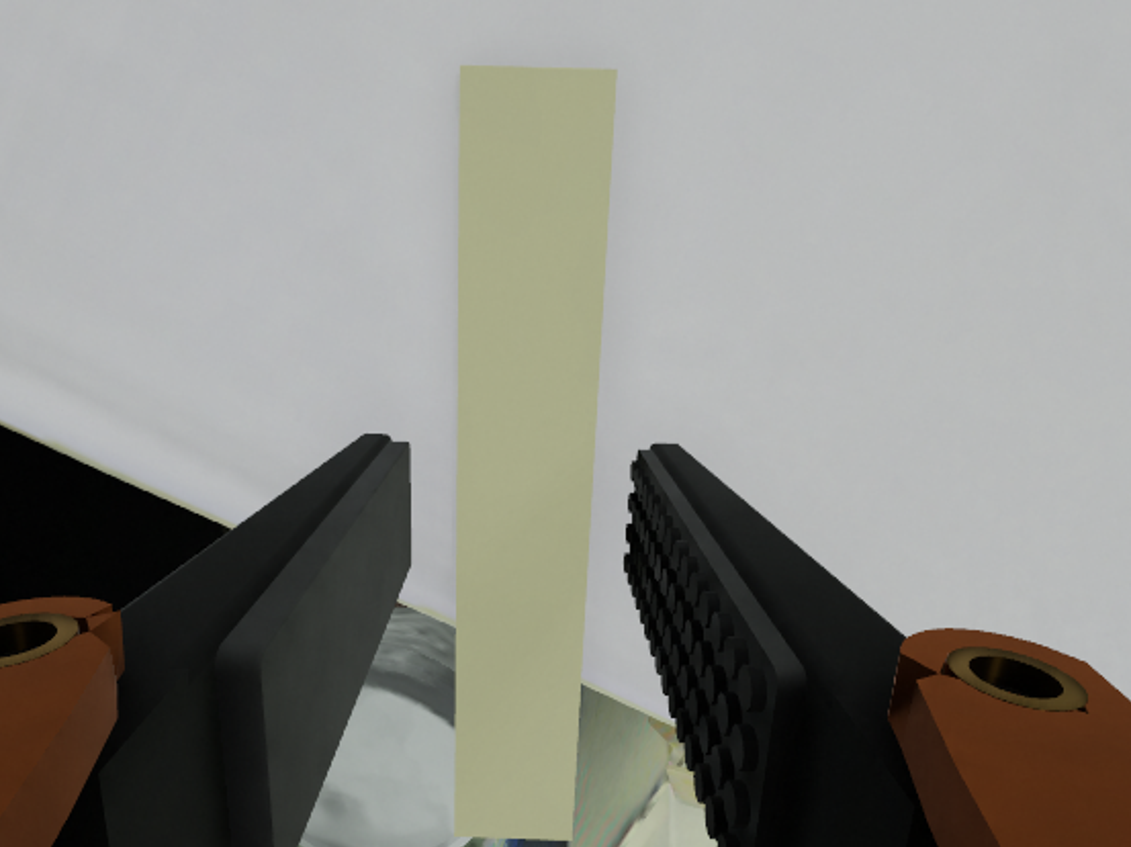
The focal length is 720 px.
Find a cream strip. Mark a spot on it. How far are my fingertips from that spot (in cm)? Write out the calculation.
Where the fingertips would meet: pixel (518, 509), depth ≈ 10.9 cm
Cream strip: pixel (536, 219), depth ≈ 11.8 cm
Ahead = object depth − fingertip depth = 11.8 − 10.9 = 0.9 cm
Right of the fingertips ≈ 0.3 cm
Down from the fingertips ≈ -4.7 cm
Total distance = √(ahead² + right² + down²) = √(0.9² + 0.3² + (-4.7)²) = 4.8 cm
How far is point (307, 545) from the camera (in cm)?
6.6
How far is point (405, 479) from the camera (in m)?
0.104
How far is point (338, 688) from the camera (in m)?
0.068
